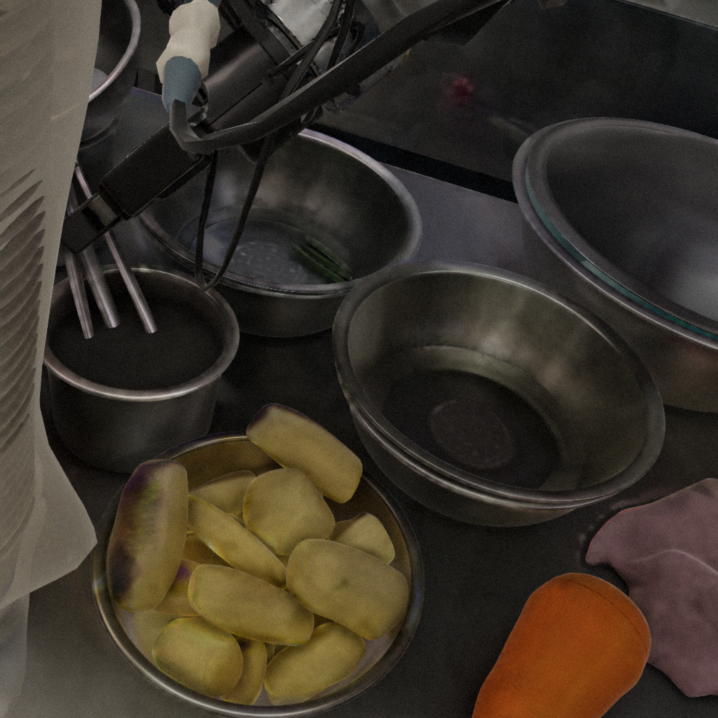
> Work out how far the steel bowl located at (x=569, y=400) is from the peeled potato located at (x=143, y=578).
That's roughly 36.7 cm.
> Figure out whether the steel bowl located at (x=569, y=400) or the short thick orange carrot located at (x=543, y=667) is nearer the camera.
The short thick orange carrot, by the look of it.
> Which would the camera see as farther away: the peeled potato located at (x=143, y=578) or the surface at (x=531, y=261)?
Farther: the surface at (x=531, y=261)
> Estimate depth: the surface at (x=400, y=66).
Approximately 183.2 cm.
